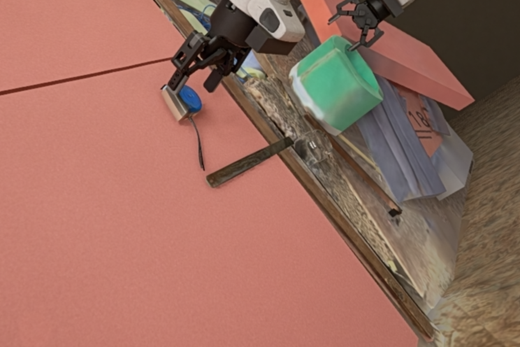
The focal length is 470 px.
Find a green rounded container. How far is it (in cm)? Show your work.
Pixel: (335, 96)
Edge pixels: (310, 53), (359, 117)
Span in pixels = √((359 − 310)² + (117 − 53)²) = 81 px
Physical span ≈ 22.8 cm
Distance from the camera = focal length × physical span / span in pixels = 470 × 22.8 / 81 = 132.3 cm
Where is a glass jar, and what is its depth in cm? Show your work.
Pixel: (318, 145)
Edge pixels: (304, 133), (322, 160)
Span in pixels = √((322 − 304)² + (160 − 133)²) = 32 px
Physical span ≈ 7.6 cm
Distance from the camera = focal length × physical span / span in pixels = 470 × 7.6 / 32 = 111.6 cm
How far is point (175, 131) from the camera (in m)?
0.726
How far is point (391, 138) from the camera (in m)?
1.515
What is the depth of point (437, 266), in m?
1.380
